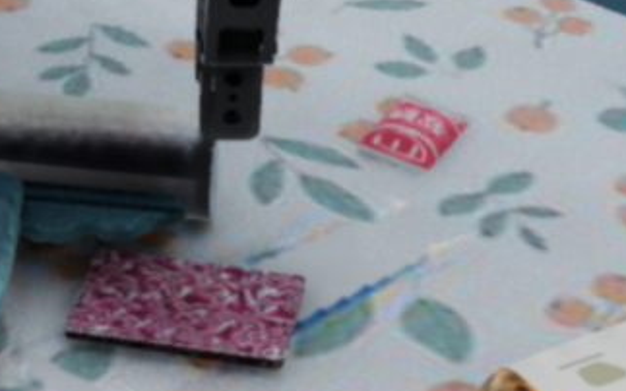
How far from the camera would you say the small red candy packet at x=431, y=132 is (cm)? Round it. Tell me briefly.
Approximately 95 centimetres.

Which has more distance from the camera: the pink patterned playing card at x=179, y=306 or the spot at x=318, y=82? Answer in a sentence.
The more distant is the spot at x=318, y=82.

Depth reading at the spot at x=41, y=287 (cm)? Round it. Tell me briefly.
About 85 centimetres from the camera.

